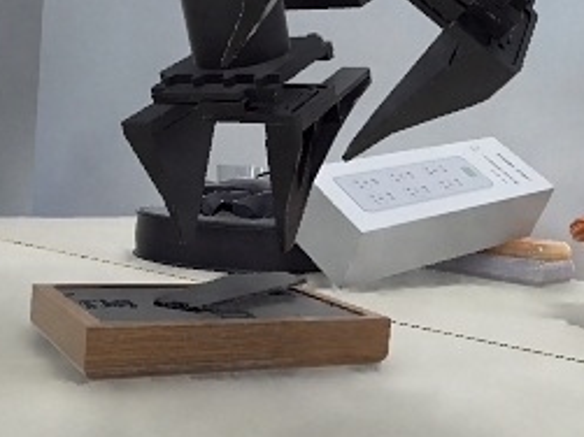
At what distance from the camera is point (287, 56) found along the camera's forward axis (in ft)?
1.629

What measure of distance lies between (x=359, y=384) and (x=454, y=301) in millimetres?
320

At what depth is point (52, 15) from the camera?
1618mm

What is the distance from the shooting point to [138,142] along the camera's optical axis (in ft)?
1.692

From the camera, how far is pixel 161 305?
48.1 cm

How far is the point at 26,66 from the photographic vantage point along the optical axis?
5.478 ft

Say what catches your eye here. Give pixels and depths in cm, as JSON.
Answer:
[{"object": "white power strip box", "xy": [492, 182], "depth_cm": 86.4}]

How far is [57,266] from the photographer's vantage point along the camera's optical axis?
0.792m

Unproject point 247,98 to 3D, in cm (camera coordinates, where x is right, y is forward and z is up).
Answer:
(-2.3, 47.5, 6.4)

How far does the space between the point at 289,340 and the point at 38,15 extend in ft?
4.407

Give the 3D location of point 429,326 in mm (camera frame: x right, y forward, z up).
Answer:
(98, 628, -77)

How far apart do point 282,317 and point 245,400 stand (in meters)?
0.077

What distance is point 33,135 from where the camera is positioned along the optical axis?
1657 mm

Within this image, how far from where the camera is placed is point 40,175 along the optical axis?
164.4cm
